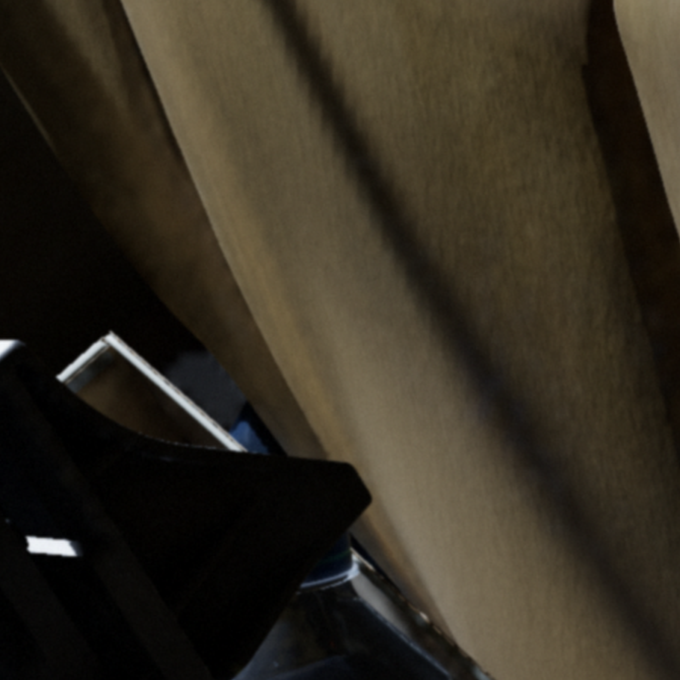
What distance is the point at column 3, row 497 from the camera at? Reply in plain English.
The point at column 3, row 497 appears at a camera distance of 86.1 centimetres.
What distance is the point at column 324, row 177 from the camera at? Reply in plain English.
The point at column 324, row 177 appears at a camera distance of 92.0 centimetres.
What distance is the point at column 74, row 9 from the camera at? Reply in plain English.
The point at column 74, row 9 appears at a camera distance of 129.9 centimetres.
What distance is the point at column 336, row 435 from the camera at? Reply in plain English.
The point at column 336, row 435 appears at a camera distance of 114.4 centimetres.
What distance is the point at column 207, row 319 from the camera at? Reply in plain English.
The point at column 207, row 319 appears at a camera distance of 139.0 centimetres.
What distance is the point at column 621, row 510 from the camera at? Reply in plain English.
The point at column 621, row 510 appears at a camera distance of 77.3 centimetres.
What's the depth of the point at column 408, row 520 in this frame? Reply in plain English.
The camera is separated from the point at column 408, row 520 by 101.7 centimetres.
